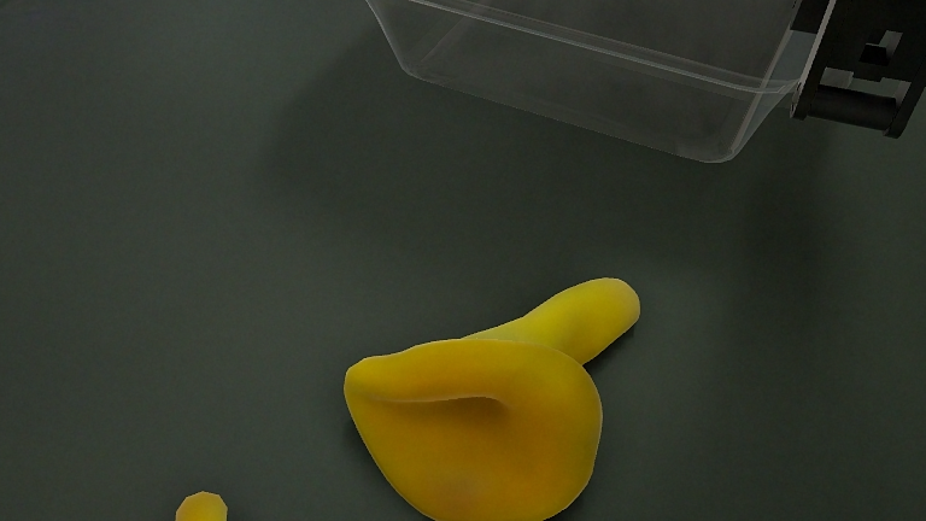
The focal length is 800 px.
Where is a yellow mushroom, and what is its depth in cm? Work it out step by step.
Location: (494, 423)
Edges: (485, 330), (550, 517)
Span in pixels = √((550 - 485)² + (517 - 330)²) = 198 px
Actual span ≈ 3.4 cm
Depth = focal length · actual span / span in pixels = 800 · 3.4 / 198 = 13.7 cm
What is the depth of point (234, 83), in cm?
22.1
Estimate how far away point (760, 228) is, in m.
0.192
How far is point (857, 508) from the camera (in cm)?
14.7
